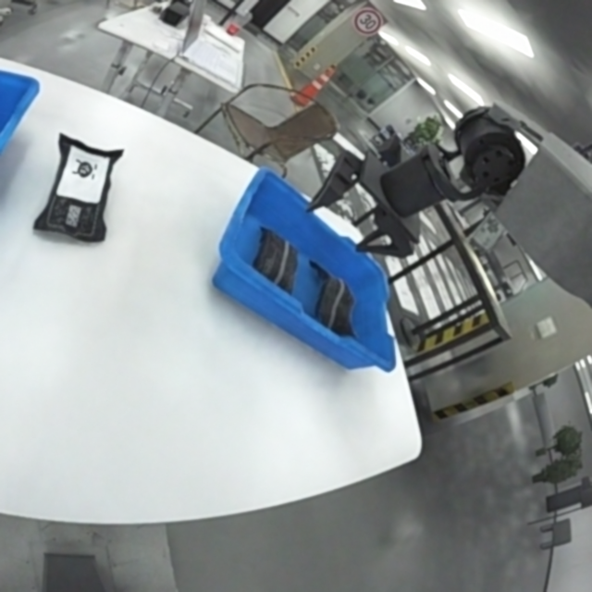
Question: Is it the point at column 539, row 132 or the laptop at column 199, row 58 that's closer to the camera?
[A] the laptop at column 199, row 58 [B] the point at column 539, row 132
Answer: [B] the point at column 539, row 132

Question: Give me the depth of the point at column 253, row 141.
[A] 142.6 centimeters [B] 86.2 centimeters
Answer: [A] 142.6 centimeters

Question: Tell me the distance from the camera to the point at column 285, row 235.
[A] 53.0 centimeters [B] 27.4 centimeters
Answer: [A] 53.0 centimeters

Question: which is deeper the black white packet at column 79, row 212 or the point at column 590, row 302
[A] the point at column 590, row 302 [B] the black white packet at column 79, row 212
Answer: [B] the black white packet at column 79, row 212

